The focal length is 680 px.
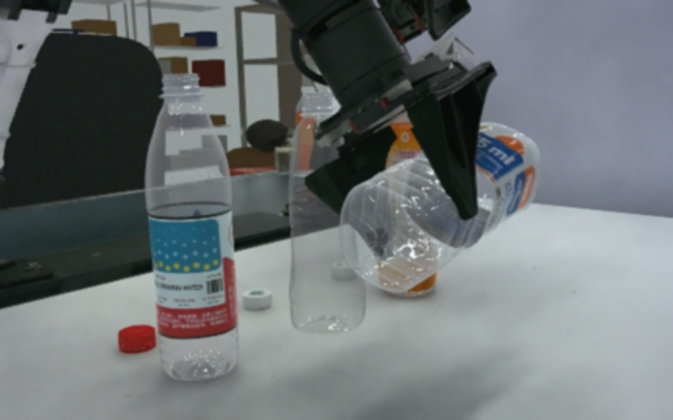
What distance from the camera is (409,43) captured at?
54.39 inches

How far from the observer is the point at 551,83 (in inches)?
46.70

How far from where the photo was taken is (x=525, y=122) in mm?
1231

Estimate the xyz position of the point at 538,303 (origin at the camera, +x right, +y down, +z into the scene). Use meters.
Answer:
(0.199, 0.093, 0.665)

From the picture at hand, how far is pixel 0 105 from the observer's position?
64.0 cm

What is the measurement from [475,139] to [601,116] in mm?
793

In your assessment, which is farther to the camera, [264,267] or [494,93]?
[494,93]

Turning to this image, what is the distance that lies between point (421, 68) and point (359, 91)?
0.143 feet

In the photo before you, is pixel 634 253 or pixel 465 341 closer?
pixel 465 341

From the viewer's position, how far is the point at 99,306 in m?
0.692

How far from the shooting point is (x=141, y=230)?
1031 mm

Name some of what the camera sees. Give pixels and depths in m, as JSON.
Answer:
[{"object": "red bottle cap", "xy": [141, 335], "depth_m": 0.566}, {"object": "clear bottle", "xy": [189, 286], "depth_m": 0.487}]

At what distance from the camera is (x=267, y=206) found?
47.51 inches

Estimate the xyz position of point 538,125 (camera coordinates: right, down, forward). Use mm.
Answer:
(363, -152, 1215)

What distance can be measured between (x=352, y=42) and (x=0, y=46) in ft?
1.139

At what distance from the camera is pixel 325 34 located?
1.464ft

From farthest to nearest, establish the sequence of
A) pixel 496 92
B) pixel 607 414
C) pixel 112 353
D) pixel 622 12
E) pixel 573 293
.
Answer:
pixel 496 92, pixel 622 12, pixel 573 293, pixel 112 353, pixel 607 414

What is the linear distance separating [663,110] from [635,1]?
17.9cm
